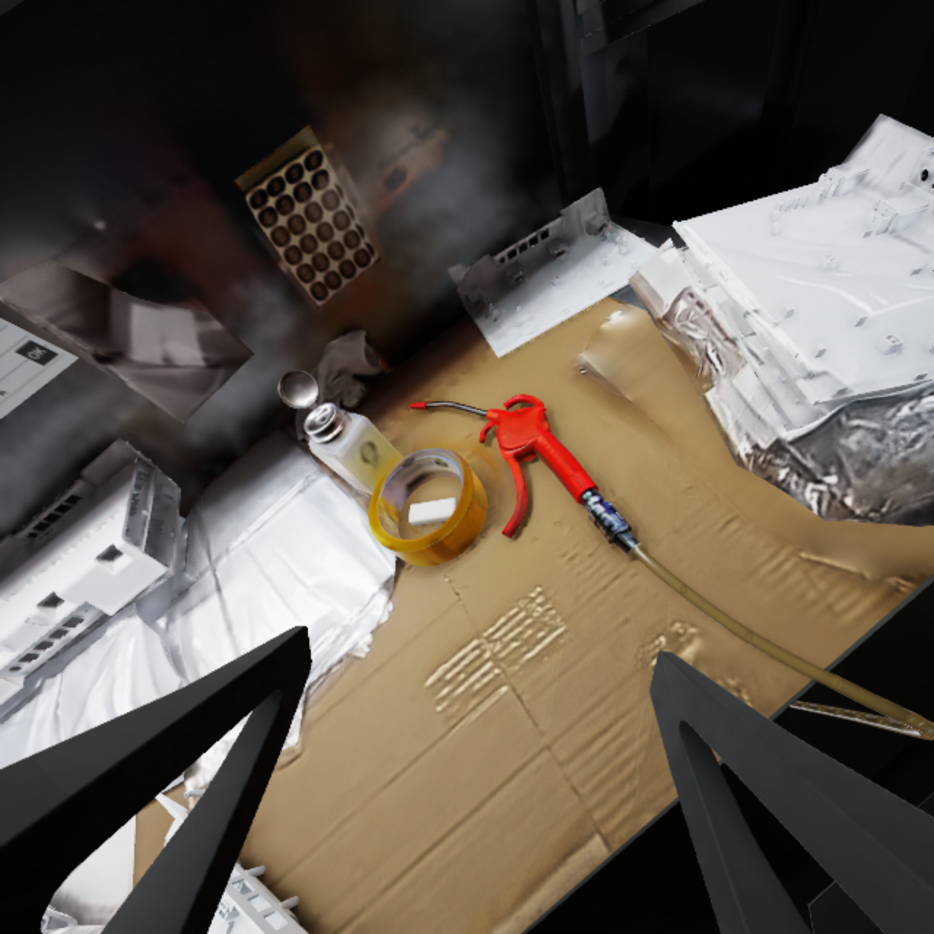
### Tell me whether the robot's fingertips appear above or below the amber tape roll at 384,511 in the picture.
below

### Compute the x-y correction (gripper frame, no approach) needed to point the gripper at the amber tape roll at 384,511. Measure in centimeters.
9.8 centimeters left and 8.1 centimeters down

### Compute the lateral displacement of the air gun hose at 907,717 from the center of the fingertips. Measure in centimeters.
21.7 centimeters right

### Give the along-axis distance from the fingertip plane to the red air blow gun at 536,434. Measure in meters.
0.268 meters

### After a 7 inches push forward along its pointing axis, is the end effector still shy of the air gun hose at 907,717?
nope

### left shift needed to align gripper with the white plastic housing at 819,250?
nope

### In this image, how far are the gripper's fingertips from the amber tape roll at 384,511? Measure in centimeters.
28.3 centimeters

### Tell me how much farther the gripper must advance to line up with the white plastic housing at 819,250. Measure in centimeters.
26.8 centimeters

